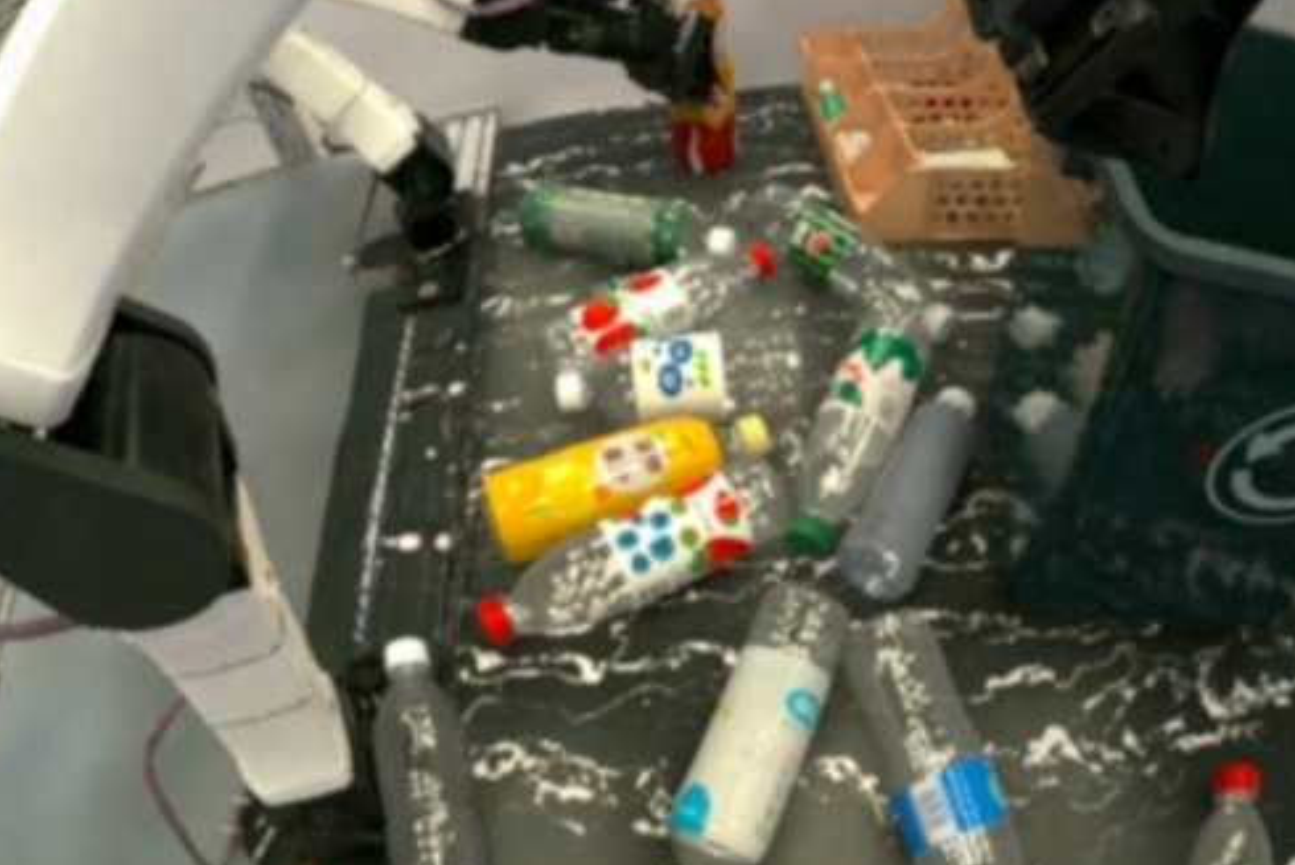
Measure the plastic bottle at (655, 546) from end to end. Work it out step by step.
Physical size: about 21.4 cm
Edges: (502, 619), (782, 486)
Apparent size = sqrt((782 - 502)^2 + (619 - 486)^2) = 310 px
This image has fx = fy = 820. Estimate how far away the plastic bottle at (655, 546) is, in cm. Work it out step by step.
Distance = focal length * physical size / apparent size = 820 * 21.4 / 310 = 56.6 cm
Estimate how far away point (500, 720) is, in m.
0.57
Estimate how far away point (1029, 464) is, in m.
0.47
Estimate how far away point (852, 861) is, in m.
0.46
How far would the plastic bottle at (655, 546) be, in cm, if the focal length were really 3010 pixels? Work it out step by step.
Distance = focal length * physical size / apparent size = 3010 * 21.4 / 310 = 207.8 cm
